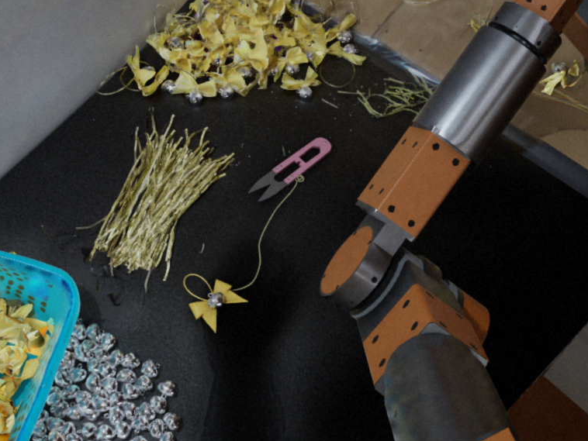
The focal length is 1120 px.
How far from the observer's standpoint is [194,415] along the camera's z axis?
3.434 ft

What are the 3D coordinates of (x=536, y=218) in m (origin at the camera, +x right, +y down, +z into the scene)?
(0.257, -0.002, 1.191)

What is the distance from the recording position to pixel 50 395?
1.02 metres

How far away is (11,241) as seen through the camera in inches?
43.94

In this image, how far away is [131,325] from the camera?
3.559 ft

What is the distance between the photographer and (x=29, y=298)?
105.5 cm

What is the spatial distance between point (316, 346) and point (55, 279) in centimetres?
25.8

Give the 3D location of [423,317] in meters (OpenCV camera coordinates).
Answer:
(0.082, 0.061, 0.710)

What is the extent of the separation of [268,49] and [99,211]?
0.27 meters

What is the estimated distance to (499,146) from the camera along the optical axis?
123.2 cm

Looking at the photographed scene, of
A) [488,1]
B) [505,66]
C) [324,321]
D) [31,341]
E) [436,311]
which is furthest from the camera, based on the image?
[488,1]

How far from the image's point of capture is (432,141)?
0.78 metres

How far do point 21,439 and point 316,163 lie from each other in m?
0.44

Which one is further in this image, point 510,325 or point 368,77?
point 368,77

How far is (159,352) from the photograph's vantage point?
107.4 centimetres

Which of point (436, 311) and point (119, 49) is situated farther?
point (119, 49)

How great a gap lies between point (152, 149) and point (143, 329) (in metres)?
0.21
